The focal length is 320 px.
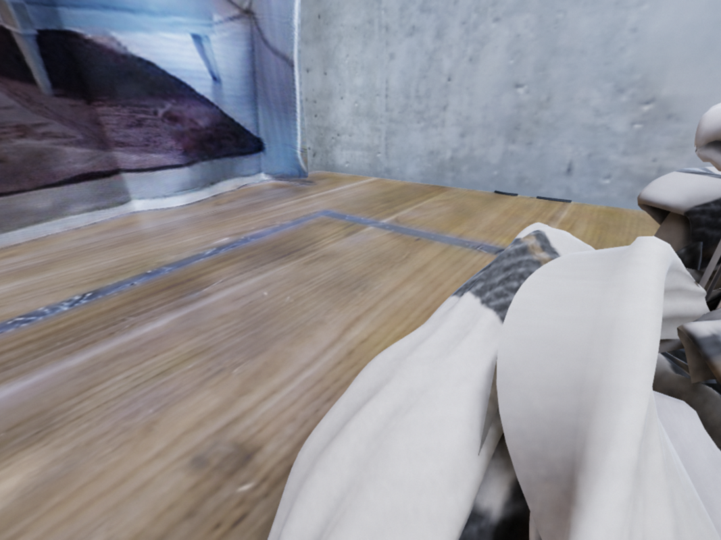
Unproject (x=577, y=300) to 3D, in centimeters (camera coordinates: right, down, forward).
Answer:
(4.7, 0.7, 6.7)

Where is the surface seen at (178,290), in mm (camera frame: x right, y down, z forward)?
(-145, 16, 263)

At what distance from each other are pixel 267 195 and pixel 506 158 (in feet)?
1.260

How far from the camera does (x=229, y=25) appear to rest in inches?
19.92

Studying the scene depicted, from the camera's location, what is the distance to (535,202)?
1.444 ft

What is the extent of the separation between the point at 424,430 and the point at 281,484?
0.216ft

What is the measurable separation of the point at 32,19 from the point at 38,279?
0.272 m

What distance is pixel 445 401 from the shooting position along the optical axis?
0.099 metres

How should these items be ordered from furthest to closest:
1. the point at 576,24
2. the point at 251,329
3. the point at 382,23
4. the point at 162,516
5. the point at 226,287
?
the point at 382,23 → the point at 576,24 → the point at 226,287 → the point at 251,329 → the point at 162,516

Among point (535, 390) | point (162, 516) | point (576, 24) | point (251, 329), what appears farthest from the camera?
point (576, 24)

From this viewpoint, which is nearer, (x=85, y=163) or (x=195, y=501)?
(x=195, y=501)

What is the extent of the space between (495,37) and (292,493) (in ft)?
1.820

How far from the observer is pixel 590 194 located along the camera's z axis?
426 millimetres

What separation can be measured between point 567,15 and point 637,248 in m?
0.473

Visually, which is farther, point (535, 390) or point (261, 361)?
point (261, 361)

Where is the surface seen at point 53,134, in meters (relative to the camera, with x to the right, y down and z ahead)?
(-0.340, -0.151, 0.370)

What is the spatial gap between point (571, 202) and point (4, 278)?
634 mm

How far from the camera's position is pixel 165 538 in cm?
11.0

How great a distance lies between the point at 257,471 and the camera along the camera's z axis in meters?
0.128

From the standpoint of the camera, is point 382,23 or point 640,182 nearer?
point 640,182

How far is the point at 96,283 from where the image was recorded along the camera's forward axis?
281 mm

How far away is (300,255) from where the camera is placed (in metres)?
0.314

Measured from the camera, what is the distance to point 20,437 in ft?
0.489
